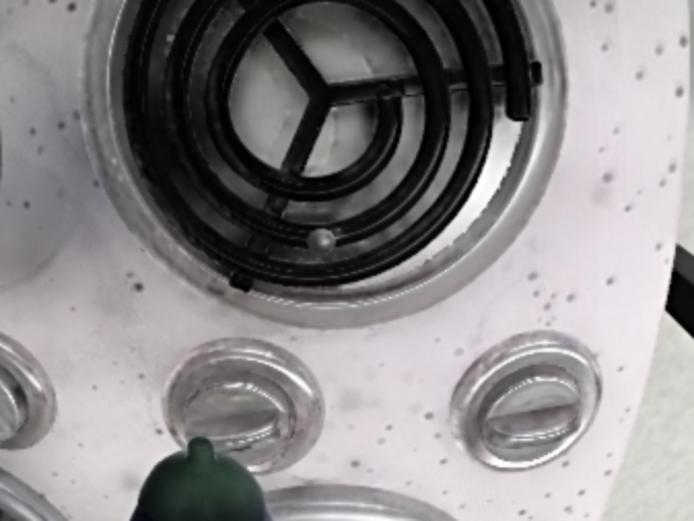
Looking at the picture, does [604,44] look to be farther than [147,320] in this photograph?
No

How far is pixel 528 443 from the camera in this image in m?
0.17

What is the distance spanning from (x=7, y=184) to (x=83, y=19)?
0.06 meters

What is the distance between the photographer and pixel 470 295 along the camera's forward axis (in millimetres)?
179

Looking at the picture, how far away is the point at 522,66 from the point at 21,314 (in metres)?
0.17

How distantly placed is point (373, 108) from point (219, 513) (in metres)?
0.10

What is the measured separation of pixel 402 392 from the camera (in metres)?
0.19

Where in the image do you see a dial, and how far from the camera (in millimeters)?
(542,394), 179 millimeters

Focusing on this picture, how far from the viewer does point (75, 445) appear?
19.8cm

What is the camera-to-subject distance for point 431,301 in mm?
168

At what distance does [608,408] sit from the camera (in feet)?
0.65

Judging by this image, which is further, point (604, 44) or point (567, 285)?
point (567, 285)

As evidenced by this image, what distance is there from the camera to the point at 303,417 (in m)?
0.19

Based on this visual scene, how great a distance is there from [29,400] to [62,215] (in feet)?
0.23

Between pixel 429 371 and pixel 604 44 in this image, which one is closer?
pixel 604 44

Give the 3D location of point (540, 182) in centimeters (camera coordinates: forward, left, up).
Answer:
(15.6, -5.3, 2.0)

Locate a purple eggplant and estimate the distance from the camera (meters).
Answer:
(200, 511), 0.083 meters

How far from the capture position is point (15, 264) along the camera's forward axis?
0.17 m

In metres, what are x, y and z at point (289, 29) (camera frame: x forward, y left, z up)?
(0.143, 0.013, 0.058)
